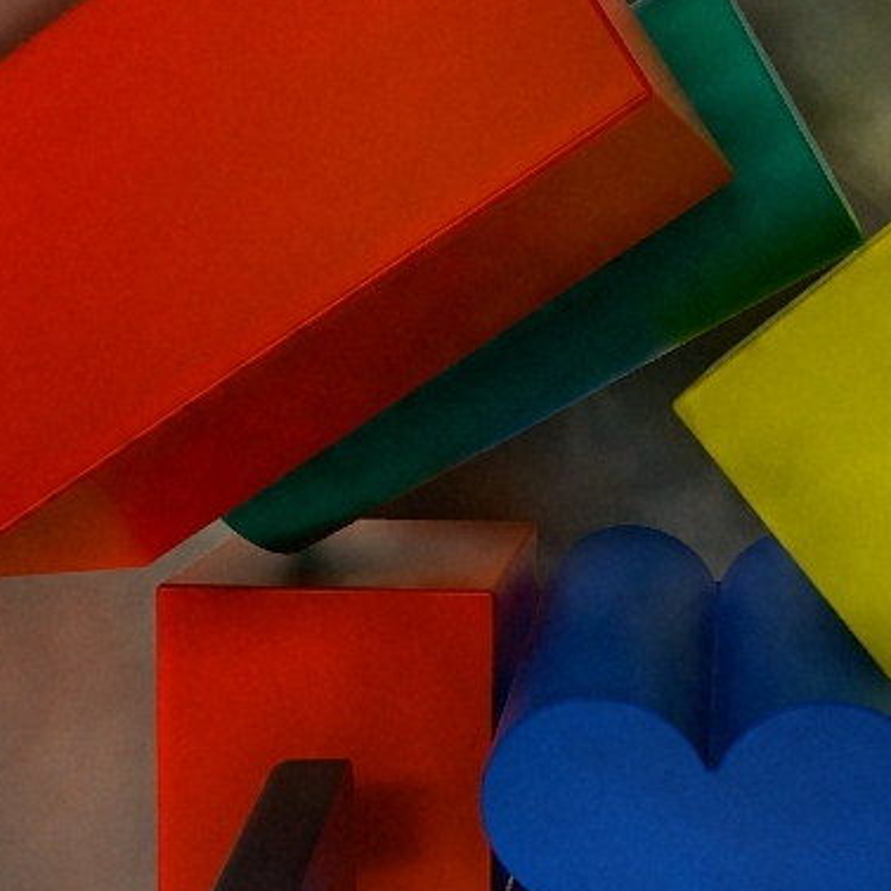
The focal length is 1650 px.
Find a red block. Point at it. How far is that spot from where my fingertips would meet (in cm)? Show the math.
Where the fingertips would meet: pixel (700, 866), depth ≈ 13.4 cm
Red block: pixel (258, 206), depth ≈ 10.8 cm
Ahead = object depth − fingertip depth = 10.8 − 13.4 = -2.6 cm
Right of the fingertips ≈ -3.0 cm
Down from the fingertips ≈ -5.3 cm
Straight-line distance = √(ahead² + right² + down²) = √((-2.6)² + (-3.0)² + (-5.3)²) = 6.6 cm
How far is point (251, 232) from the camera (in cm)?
10.8
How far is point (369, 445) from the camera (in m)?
0.140
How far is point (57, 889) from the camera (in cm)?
15.3
